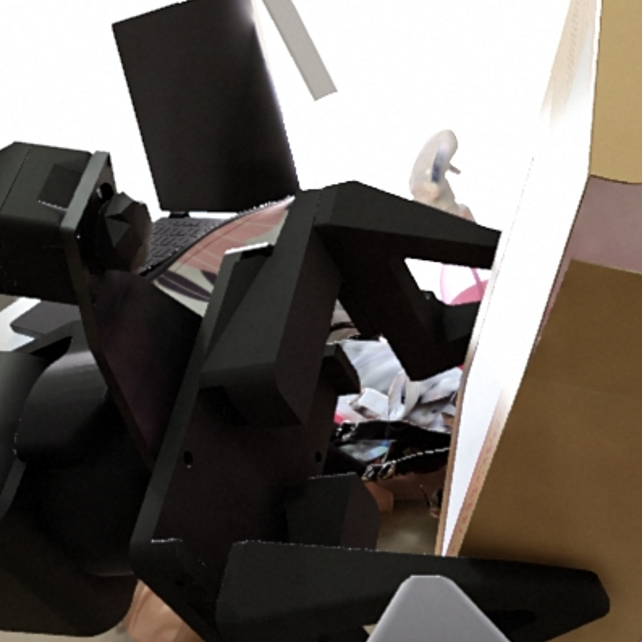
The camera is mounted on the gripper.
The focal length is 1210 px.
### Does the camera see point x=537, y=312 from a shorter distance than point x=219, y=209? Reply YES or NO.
YES

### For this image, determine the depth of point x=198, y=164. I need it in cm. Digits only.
129.7

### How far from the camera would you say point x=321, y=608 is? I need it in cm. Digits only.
24.7

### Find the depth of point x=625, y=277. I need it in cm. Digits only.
18.2

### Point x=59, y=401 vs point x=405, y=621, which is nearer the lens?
point x=405, y=621

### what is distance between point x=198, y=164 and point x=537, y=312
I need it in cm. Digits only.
112.2

